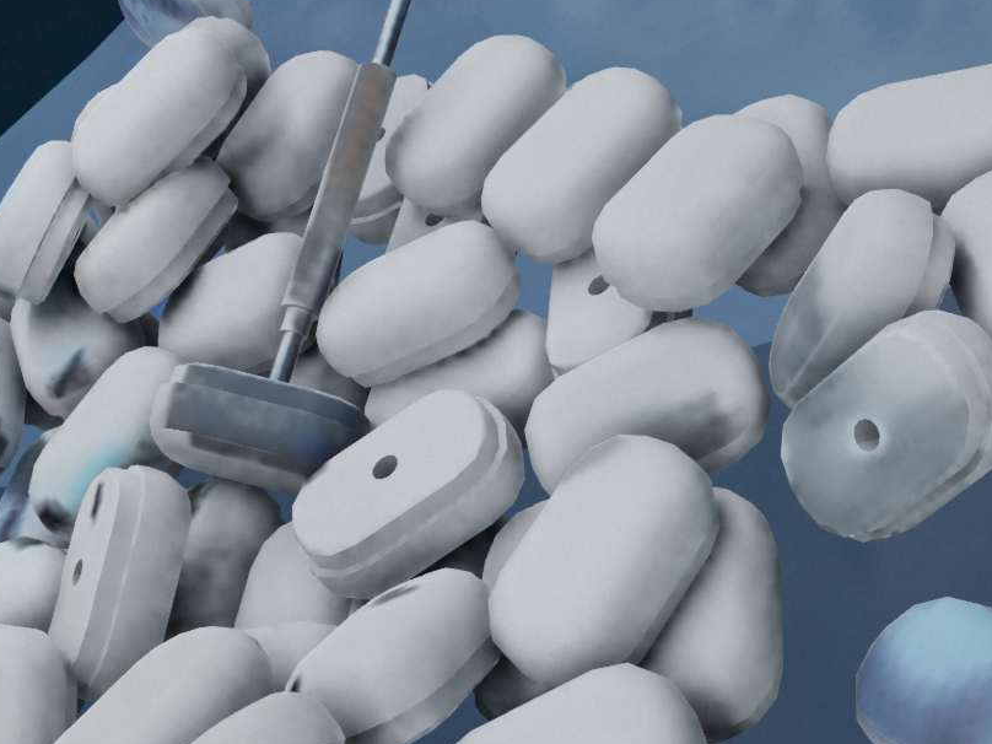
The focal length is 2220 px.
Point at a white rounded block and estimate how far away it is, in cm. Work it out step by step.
Pixel: (410, 469)
Endpoints: (304, 563), (510, 424)
Size in pixels = √((510 - 304)² + (563 - 424)²) = 249 px
Actual size ≈ 3.3 cm
Distance = focal length · actual size / size in pixels = 2220 · 3.3 / 249 = 29.4 cm
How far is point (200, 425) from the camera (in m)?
0.317
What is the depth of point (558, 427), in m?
0.289
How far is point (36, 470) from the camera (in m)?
0.344
